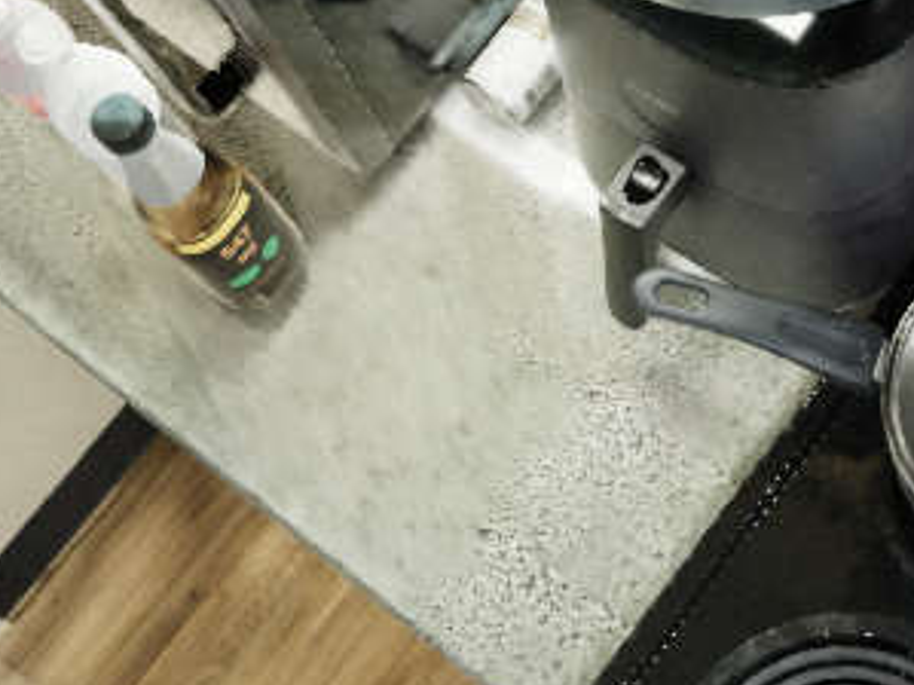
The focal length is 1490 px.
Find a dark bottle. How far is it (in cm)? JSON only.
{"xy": [209, 197], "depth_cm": 96.0}
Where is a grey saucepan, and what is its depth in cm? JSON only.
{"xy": [857, 368], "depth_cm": 85.6}
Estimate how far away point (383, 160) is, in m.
1.09
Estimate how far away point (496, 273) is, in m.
1.06
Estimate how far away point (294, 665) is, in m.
1.90
